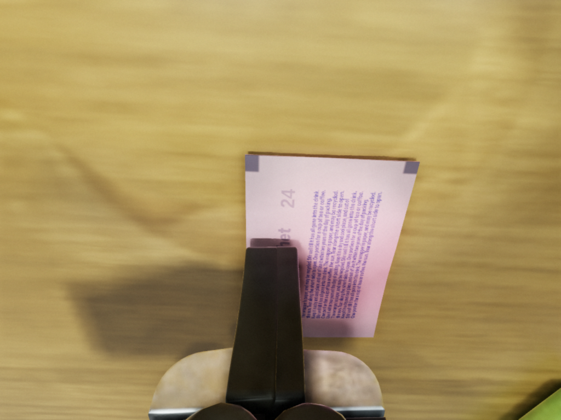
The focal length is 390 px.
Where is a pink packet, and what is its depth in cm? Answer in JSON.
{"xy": [349, 198], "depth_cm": 8.2}
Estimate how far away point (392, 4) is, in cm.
6.6
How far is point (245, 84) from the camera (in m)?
0.073
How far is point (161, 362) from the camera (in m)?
0.117
